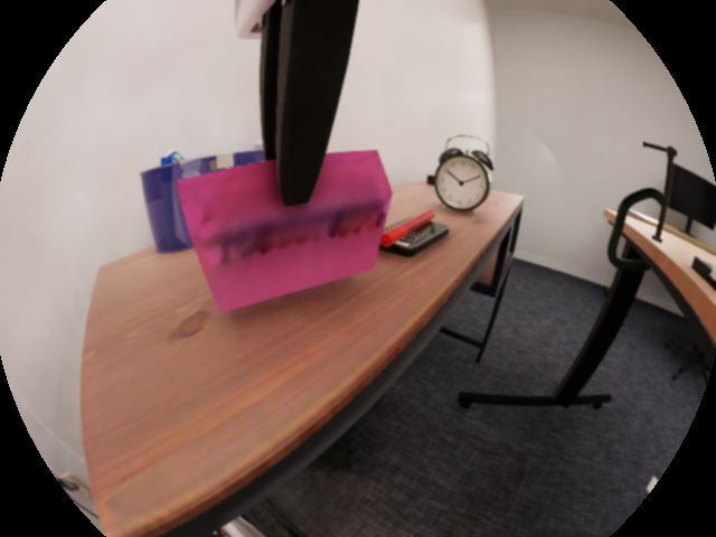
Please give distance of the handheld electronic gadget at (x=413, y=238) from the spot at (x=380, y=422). 79.1 cm.
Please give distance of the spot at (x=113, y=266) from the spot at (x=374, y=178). 34.4 cm.
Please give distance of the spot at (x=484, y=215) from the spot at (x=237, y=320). 41.1 cm.
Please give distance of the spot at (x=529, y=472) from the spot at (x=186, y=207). 104.1 cm.
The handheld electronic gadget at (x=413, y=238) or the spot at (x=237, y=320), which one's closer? The spot at (x=237, y=320).
